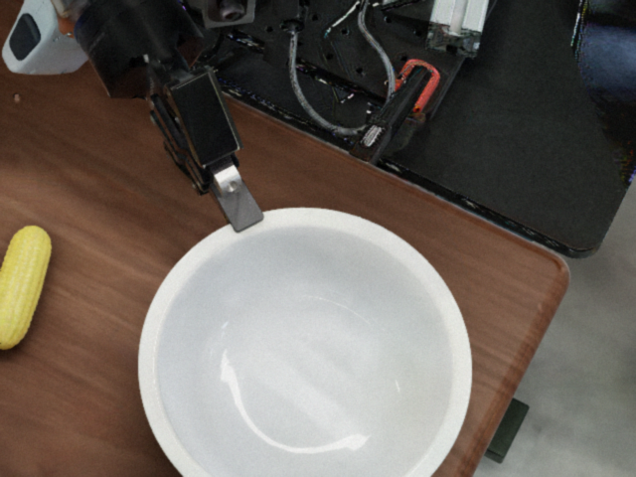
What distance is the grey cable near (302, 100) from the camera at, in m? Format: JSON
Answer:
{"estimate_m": 1.227}
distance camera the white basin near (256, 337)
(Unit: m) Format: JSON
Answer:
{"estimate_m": 1.127}
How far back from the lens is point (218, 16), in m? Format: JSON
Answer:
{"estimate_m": 1.192}
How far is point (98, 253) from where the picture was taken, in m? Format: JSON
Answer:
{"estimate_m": 1.162}
